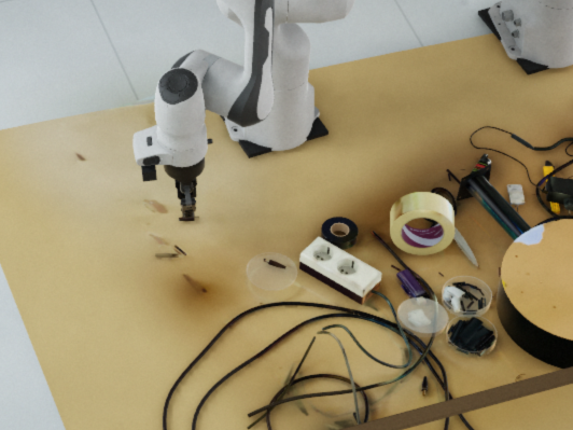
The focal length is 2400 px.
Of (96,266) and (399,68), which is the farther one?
(399,68)

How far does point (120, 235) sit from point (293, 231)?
32.1 cm

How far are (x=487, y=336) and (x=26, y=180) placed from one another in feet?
3.016

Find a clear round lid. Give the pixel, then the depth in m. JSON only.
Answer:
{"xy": [256, 266], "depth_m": 4.382}

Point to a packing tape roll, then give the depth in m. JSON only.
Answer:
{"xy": [428, 202], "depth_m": 4.362}

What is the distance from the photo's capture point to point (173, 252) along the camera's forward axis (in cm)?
439.7

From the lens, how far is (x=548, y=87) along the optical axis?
4783 millimetres

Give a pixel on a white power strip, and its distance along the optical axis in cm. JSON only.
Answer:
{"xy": [349, 273], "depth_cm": 435.4}

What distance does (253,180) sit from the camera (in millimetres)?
4544

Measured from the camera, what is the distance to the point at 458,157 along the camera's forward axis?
4.623 meters

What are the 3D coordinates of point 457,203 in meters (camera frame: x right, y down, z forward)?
(0.322, -0.022, 4.535)

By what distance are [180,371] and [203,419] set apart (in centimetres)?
11.6

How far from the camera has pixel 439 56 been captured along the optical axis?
15.846 ft

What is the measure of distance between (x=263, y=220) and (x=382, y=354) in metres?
0.386

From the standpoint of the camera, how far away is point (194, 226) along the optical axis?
444.8 cm

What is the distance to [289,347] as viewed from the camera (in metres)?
4.250

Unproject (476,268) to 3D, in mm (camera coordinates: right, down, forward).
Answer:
(349, 99, 4415)

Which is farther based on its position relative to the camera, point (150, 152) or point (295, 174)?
point (295, 174)

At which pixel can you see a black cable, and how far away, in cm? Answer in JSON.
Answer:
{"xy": [227, 326], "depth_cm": 426.8}

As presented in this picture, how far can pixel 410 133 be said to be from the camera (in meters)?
4.665

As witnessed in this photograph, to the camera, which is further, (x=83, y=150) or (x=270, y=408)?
(x=83, y=150)
